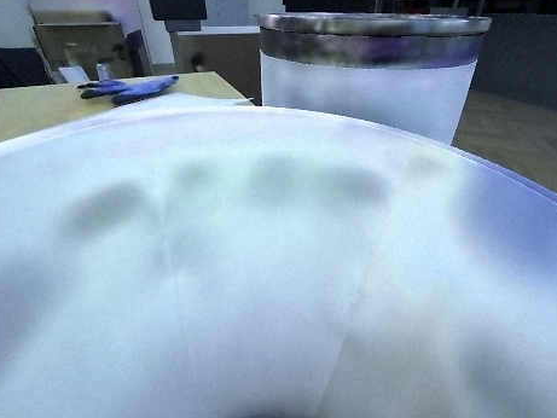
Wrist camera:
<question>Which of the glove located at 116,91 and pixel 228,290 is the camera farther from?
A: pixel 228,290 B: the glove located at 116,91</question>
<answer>B</answer>
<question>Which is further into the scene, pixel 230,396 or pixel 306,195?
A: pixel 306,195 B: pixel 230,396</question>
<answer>B</answer>
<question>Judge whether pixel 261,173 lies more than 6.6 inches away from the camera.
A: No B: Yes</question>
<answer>A</answer>
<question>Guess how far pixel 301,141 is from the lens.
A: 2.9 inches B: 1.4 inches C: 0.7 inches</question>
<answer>A</answer>
